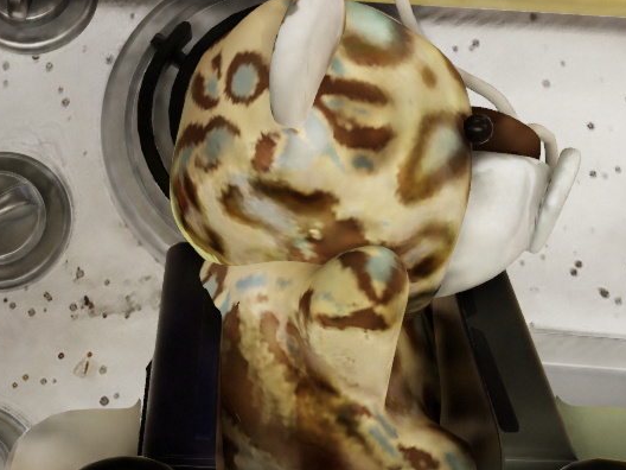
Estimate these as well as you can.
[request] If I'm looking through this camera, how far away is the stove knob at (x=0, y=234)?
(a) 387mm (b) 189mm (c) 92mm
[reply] a
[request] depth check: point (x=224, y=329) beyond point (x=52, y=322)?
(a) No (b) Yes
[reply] a
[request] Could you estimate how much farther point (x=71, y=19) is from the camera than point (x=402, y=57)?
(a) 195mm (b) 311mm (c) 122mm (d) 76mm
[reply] b
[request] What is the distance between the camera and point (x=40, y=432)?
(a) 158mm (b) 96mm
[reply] b
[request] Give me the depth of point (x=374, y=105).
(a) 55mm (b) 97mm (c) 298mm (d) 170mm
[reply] b
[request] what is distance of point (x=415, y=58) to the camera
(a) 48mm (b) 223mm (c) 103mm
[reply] c
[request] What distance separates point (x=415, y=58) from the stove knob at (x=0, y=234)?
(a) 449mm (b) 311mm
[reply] b
